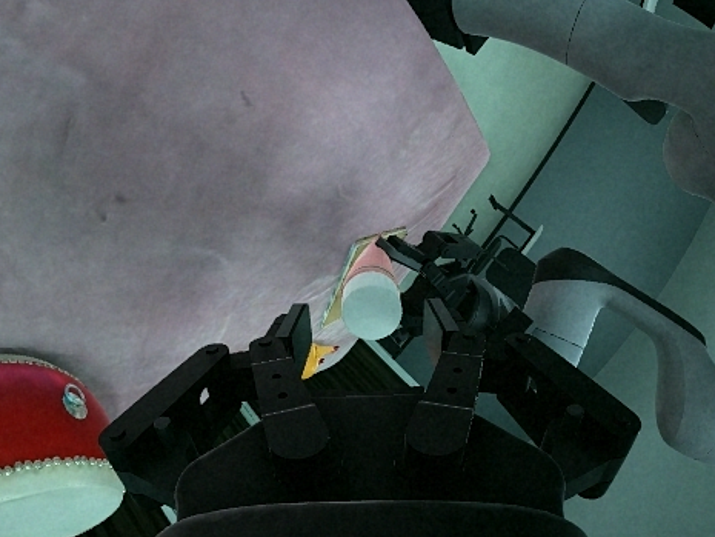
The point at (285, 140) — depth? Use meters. In this image, the depth of the point at (285, 140) is roughly 0.296 m.
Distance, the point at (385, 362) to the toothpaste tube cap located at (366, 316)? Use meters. distance from the point at (385, 362) to the toothpaste tube cap located at (366, 316) is roughly 0.963 m
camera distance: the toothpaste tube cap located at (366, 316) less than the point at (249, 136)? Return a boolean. True
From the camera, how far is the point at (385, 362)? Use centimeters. Along the camera's viewing axis, the point at (385, 362) is 108.5 cm out.
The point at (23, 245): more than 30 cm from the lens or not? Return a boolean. False
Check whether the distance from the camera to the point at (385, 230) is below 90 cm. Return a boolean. True
